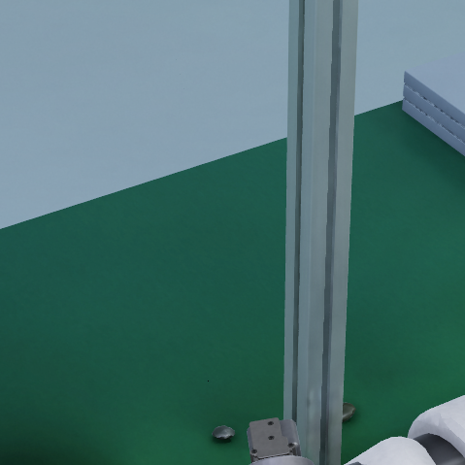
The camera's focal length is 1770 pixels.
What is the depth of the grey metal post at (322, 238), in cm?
160.4
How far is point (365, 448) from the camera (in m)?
1.855
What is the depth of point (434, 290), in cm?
207.4
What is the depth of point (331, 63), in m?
1.461
